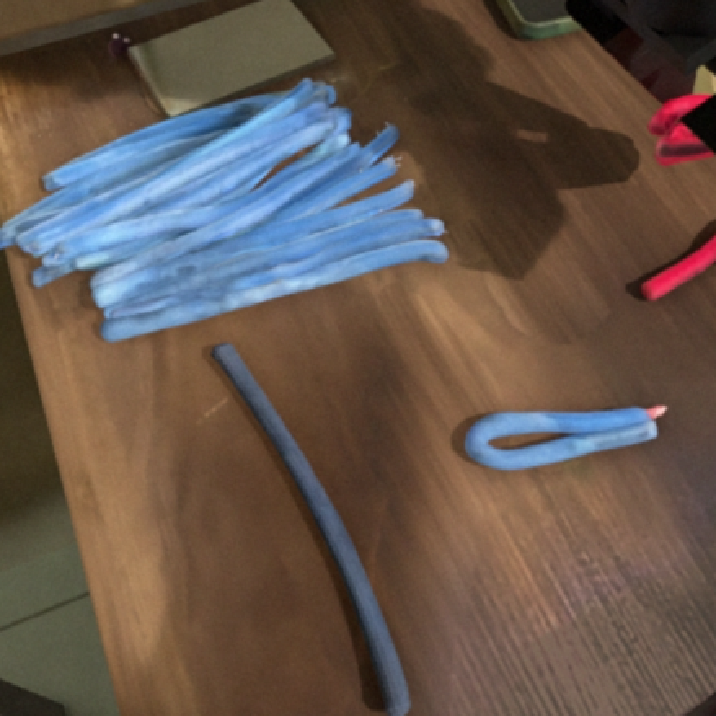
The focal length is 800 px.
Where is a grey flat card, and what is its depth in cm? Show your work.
Location: (199, 69)
Edge pixels: (146, 86), (312, 26)
Apparent size = sqrt((312 - 146)**2 + (86 - 26)**2) = 177 px
True size ~ 9.9 cm
Depth = focal length * true size / apparent size = 800 * 9.9 / 177 = 44.7 cm
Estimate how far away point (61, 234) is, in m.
0.357
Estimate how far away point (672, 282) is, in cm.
34.9
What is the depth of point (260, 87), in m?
0.427
